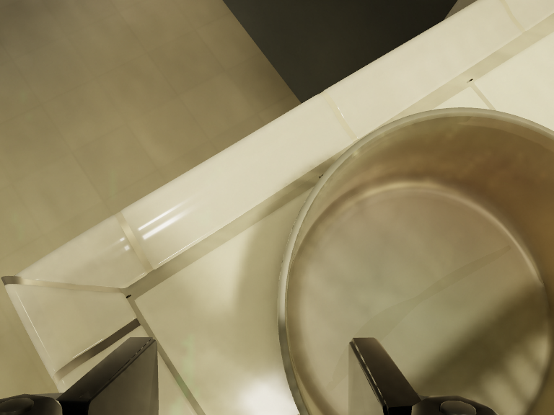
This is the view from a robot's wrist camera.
depth check: pixel [441, 93] vs pixel [133, 334], which is farther
pixel [441, 93]
whats closer to the camera pixel [544, 279] or pixel [44, 231]
pixel [544, 279]
I want to know how far pixel [126, 86] is from the camera. (in centimeters) Digits only.
124.1
Any idea how far pixel [126, 86] is from pixel [44, 231]? (in centimeters) Digits only.
42.8
Is distance camera to pixel [474, 344] smaller than 48 cm? Write 1 for yes and 0 for no.
1
Work out how far pixel [544, 279] is from pixel [248, 140]. (in centimeters) Digits only.
16.7
What's the depth of pixel [248, 140] in this frame? (in centimeters) Digits only.
24.1
